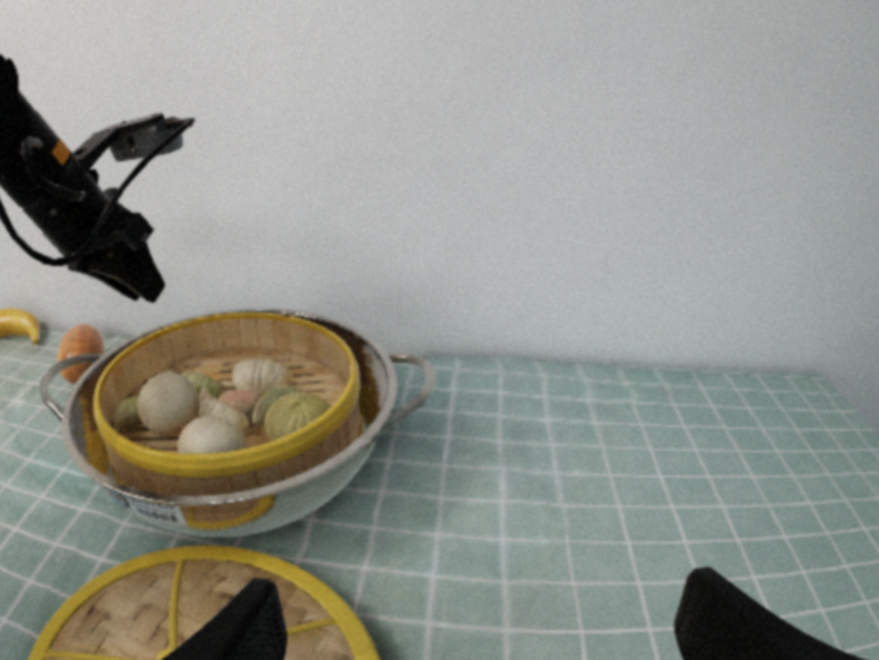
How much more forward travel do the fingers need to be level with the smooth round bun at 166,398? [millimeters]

It's 243 mm.

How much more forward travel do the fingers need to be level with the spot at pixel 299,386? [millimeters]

It's 337 mm.

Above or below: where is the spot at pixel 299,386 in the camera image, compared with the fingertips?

The spot at pixel 299,386 appears above the fingertips in the camera image.

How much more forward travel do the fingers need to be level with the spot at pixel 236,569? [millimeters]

It's 161 mm.

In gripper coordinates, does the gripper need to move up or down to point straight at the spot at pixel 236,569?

Go down.

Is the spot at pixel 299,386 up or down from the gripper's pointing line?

Move down.

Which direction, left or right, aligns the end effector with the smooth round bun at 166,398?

left

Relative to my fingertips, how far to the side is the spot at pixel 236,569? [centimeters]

From here, 14.2 cm left.

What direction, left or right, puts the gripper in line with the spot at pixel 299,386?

Hmm, left.

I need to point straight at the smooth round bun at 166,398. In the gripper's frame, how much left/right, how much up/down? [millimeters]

It's 216 mm left and 40 mm down.

